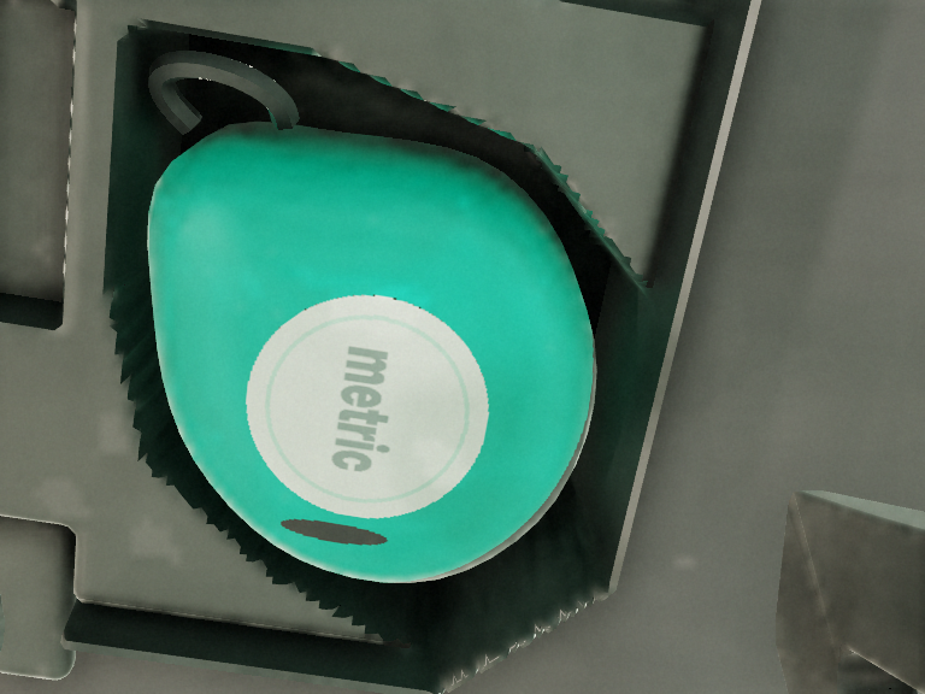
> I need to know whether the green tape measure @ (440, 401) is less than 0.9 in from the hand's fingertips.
Nope.
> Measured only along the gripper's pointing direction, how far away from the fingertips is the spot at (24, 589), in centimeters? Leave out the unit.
6.5
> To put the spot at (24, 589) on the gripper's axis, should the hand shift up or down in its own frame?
down
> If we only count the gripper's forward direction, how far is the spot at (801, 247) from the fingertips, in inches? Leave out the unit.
3.4
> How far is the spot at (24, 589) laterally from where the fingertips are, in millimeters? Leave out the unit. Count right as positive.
-61
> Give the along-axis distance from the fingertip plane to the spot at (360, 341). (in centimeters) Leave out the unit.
4.4
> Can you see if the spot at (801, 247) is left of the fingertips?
Nope.
